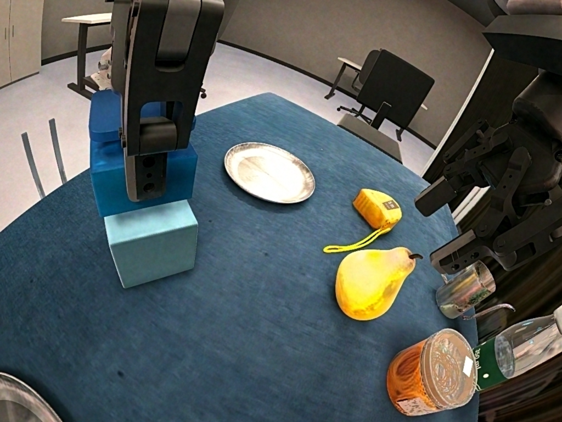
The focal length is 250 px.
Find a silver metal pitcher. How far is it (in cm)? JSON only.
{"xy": [457, 300], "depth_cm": 26.0}
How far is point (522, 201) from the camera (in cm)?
10.5
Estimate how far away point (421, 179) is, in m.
0.612
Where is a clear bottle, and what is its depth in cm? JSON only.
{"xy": [505, 355], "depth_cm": 14.7}
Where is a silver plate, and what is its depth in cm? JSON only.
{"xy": [273, 171], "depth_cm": 36.8}
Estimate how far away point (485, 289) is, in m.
0.228
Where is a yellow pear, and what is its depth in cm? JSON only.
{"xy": [385, 273], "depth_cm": 19.6}
